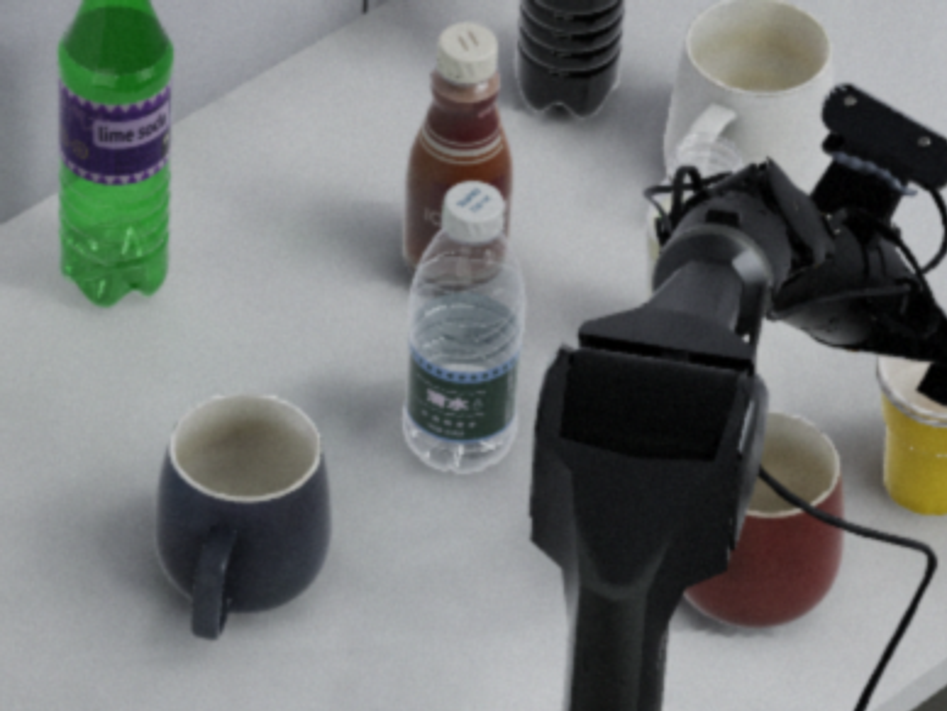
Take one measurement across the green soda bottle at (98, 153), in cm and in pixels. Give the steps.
Actual span: about 5.9 cm
Edge pixels: (58, 153), (170, 153)
Span in pixels = 170 - 58 = 112 px
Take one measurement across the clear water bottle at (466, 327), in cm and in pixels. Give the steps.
Actual span: about 5.9 cm
Edge pixels: (408, 324), (522, 330)
Span in pixels = sqrt((522 - 408)^2 + (330 - 324)^2) = 114 px
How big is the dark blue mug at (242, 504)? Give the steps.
Actual span: about 11.3 cm
Edge pixels: (242, 393), (242, 613)
Span in pixels = 613 - 393 = 220 px
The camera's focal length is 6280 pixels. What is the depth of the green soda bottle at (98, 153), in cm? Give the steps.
Depth = focal length * actual span / span in pixels = 6280 * 5.9 / 112 = 330.8 cm
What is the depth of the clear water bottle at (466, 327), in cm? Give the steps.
Depth = focal length * actual span / span in pixels = 6280 * 5.9 / 114 = 325.0 cm
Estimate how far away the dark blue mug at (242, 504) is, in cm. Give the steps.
Depth = focal length * actual span / span in pixels = 6280 * 11.3 / 220 = 322.6 cm
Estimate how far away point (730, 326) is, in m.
2.86
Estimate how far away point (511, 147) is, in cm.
351.5
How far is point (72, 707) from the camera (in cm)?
319.6
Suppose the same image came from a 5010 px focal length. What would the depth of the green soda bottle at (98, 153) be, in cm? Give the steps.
Depth = focal length * actual span / span in pixels = 5010 * 5.9 / 112 = 263.9 cm
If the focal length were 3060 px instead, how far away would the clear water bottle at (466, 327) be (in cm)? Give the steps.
Depth = focal length * actual span / span in pixels = 3060 * 5.9 / 114 = 158.4 cm
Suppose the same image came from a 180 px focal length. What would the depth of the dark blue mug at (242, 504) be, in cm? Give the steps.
Depth = focal length * actual span / span in pixels = 180 * 11.3 / 220 = 9.2 cm
